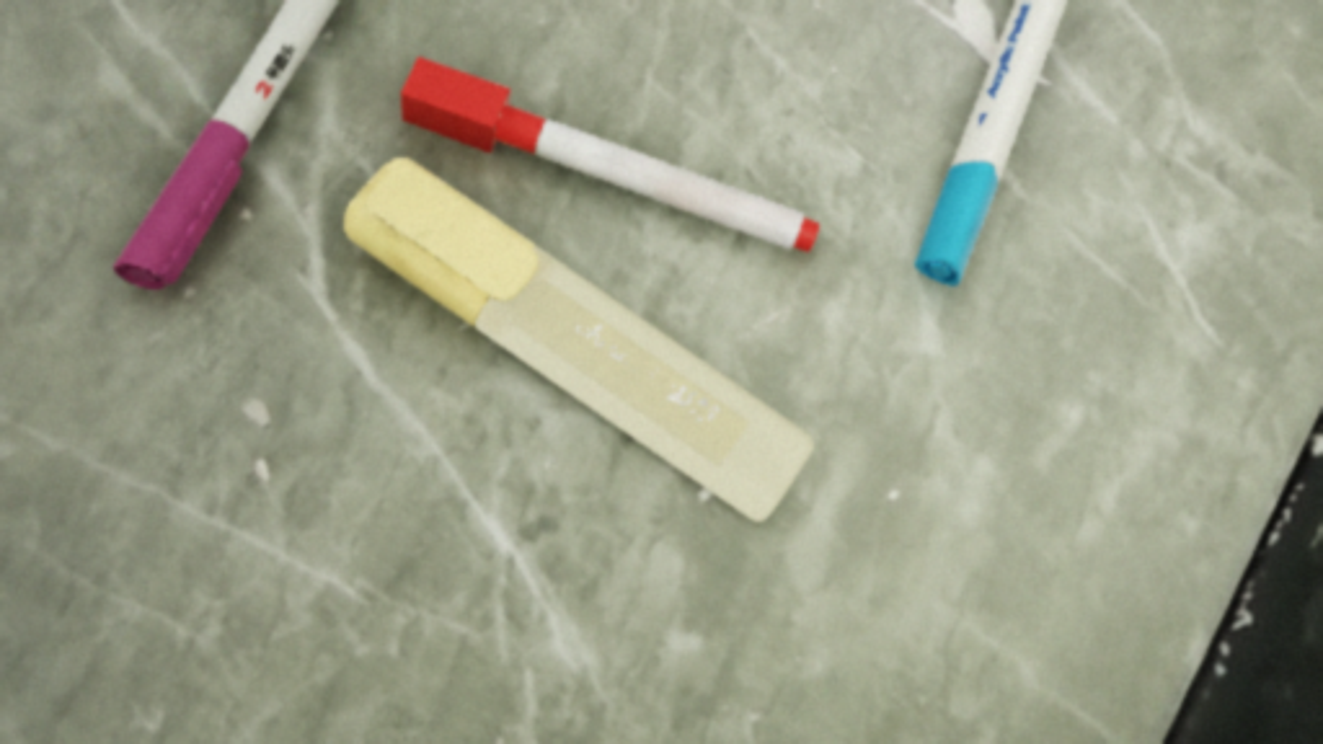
From the lens, the yellow highlighter pen at (688, 435) is about 29 cm away.
Edge to edge, the yellow highlighter cap at (448, 226) spans 2 cm.
The yellow highlighter pen at (688, 435) and the purple marker cap at (158, 259) sit about 12 cm from each other.
The straight-line distance between the blue marker cap at (957, 218) and the red marker cap at (450, 96) is 13 cm.
The length of the purple marker cap at (158, 259) is about 4 cm.
If the yellow highlighter cap at (448, 226) and the yellow highlighter pen at (688, 435) were placed side by side, the bigger would be the yellow highlighter pen.
